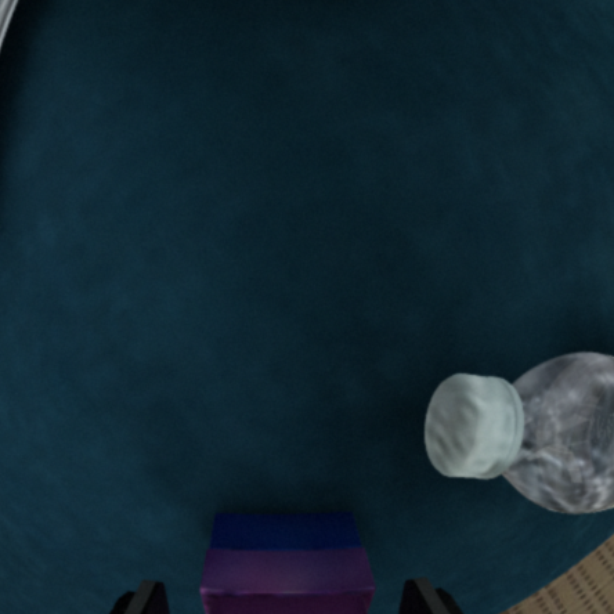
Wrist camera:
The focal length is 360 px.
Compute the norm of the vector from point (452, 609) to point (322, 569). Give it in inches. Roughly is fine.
Best guess: 2 inches.
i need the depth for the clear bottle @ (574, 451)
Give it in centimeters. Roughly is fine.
It's 8 centimeters away.
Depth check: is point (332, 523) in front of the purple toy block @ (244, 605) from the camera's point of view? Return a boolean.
False
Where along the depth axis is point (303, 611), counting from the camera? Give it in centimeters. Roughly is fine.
It's roughly 9 centimeters from the lens.
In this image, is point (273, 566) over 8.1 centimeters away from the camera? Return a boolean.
True
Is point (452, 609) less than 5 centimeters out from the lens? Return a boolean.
False
